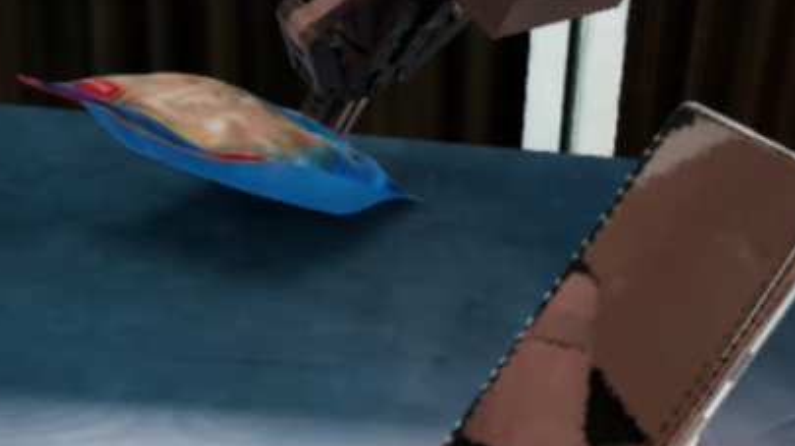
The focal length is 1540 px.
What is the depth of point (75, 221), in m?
0.700
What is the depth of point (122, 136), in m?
0.663
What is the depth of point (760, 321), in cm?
38.7
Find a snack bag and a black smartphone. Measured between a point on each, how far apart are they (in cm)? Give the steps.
Snack bag: pixel (175, 130), depth ≈ 63.7 cm
Black smartphone: pixel (674, 236), depth ≈ 41.7 cm
Gap across the image ≈ 18.8 cm
Depth gap = 63.7 - 41.7 = 22.0 cm
Straight-line distance = √(gap across the image² + depth gap²) = √(18.8² + 22.0²) = 28.9 cm
